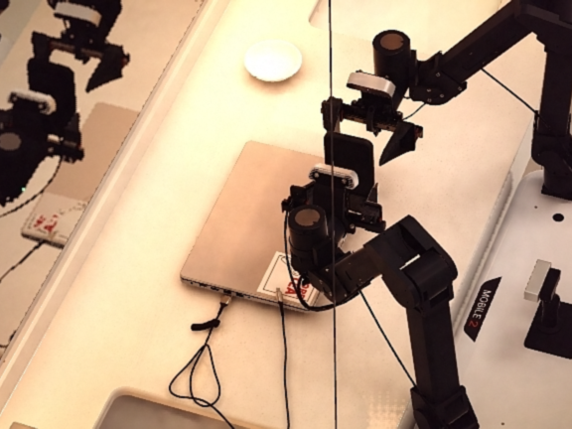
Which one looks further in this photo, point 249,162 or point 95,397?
point 249,162

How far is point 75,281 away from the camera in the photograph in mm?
4433

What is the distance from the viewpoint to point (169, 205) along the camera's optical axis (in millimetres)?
4544

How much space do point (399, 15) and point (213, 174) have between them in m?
0.515

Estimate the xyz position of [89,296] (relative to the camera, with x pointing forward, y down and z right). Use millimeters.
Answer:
(4411, 132, -315)

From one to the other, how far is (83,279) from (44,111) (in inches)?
29.92

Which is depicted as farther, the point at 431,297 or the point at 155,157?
the point at 155,157

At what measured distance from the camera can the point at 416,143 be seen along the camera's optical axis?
4628 millimetres

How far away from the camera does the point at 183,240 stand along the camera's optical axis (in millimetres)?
4489

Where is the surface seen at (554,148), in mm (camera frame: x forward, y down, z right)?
(4512, -108, 441)

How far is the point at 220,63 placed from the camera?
15.656 ft

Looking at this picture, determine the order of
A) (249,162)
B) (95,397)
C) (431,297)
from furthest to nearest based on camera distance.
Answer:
(249,162) > (95,397) > (431,297)

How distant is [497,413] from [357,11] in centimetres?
91.5

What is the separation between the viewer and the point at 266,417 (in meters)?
4.233

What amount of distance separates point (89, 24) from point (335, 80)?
3.271 ft

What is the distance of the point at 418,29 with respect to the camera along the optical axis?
4845mm

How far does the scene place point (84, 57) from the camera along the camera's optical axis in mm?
3818
